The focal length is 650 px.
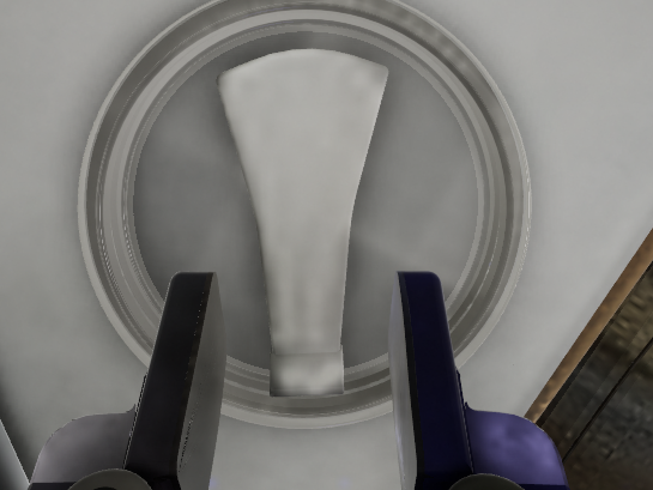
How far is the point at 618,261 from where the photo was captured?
0.15 meters

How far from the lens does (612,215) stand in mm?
146

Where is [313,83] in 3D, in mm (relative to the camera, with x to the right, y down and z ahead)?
(-3, -31, 127)

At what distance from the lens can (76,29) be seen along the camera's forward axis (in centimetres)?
13.5

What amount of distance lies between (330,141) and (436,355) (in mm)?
54

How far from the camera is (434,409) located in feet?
0.29

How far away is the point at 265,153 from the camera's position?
0.431 feet

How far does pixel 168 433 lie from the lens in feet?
0.28

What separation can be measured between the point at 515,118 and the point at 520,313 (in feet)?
0.15

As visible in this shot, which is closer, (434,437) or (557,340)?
(434,437)

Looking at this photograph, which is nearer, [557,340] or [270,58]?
[270,58]

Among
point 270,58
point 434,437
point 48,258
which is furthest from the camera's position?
point 48,258

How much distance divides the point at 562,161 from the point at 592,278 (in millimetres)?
29

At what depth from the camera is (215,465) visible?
6.42 inches

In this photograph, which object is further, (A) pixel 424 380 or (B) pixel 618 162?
(B) pixel 618 162

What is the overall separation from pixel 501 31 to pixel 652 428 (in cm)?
15.7

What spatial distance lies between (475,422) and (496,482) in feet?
0.04

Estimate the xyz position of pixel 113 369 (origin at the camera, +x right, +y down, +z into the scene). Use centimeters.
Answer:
(-5.1, 3.0, 15.6)

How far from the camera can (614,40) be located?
0.447ft

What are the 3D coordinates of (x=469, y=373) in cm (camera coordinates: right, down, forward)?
(3.4, 3.1, 15.7)

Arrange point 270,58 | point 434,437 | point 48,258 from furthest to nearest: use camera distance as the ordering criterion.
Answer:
1. point 48,258
2. point 270,58
3. point 434,437

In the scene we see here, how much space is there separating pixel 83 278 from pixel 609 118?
0.12m

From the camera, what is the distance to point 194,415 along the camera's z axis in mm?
93
